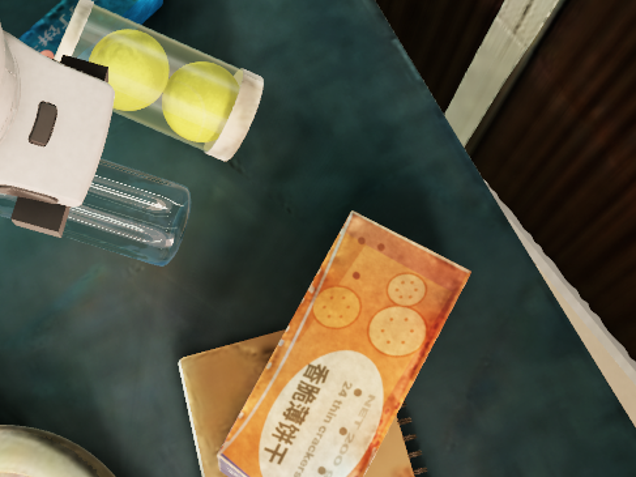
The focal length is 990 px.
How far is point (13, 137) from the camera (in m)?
0.47
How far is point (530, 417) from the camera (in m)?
0.70
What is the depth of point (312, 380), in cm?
66.5
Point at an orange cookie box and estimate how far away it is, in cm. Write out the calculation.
Position in the image: (353, 387)
Edge pixels: (278, 343), (400, 407)
Span in pixels = sqrt((400 - 278)**2 + (407 - 343)**2) = 138 px
Actual span ~ 9.0 cm
Depth = focal length * actual span / span in pixels = 990 * 9.0 / 138 = 64.6 cm
